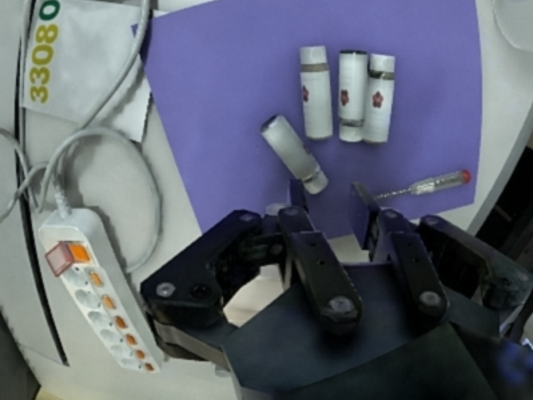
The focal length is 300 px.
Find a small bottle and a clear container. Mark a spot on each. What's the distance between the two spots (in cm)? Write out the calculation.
Small bottle: pixel (317, 102), depth: about 23.5 cm
Clear container: pixel (528, 14), depth: about 16.5 cm
Offset across the image: about 20.3 cm
Depth offset = 23.5 - 16.5 = 7.0 cm
Total distance = sqrt(offset across the image^2 + depth offset^2) = sqrt(20.3^2 + 7.0^2) = 21.5 cm
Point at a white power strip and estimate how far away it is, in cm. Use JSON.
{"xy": [111, 309], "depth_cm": 31.9}
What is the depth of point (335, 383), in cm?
3.9
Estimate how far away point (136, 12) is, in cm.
21.1
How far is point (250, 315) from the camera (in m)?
0.363
